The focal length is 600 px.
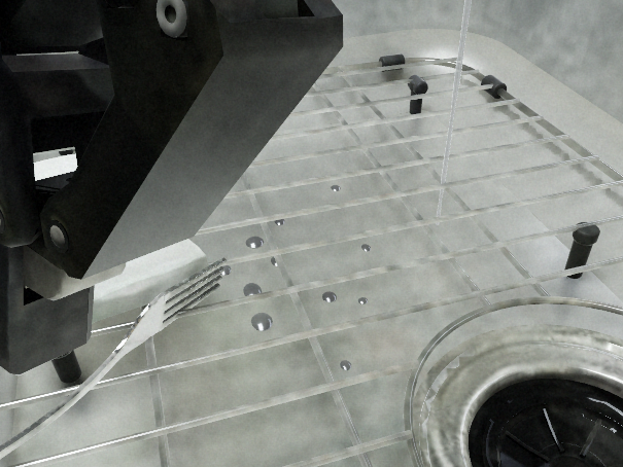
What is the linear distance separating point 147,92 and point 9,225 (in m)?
0.048

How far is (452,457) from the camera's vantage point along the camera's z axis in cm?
21.7

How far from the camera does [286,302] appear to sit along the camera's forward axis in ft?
0.926

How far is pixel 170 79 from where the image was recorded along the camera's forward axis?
7.9cm

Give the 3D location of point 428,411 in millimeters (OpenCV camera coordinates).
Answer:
(47, 72, 234)

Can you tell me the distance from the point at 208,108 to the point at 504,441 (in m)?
0.207

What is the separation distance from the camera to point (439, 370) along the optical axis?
24.9cm

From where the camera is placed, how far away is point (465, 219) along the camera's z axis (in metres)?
0.337

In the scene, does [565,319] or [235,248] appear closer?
[565,319]

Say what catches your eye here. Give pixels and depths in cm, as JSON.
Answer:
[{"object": "fork", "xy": [142, 328], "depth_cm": 21.7}]

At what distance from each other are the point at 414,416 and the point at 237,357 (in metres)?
0.078

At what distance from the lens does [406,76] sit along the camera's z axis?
0.476 meters

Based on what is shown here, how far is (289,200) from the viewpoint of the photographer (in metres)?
0.354

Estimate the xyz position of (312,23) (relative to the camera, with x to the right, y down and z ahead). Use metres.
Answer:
(0.000, -0.029, 0.086)

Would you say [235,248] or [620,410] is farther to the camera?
[235,248]

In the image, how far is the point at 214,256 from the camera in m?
0.310

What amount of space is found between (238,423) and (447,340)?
99mm

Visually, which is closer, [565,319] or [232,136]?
[232,136]
